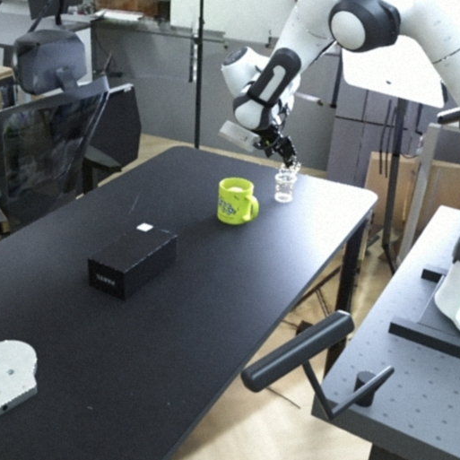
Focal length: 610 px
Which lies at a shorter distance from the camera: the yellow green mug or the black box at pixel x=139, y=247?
black box

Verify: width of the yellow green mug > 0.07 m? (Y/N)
Y.

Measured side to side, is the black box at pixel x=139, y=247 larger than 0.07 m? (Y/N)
Y.

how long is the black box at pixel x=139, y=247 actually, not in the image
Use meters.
0.22

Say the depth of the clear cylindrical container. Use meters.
1.68

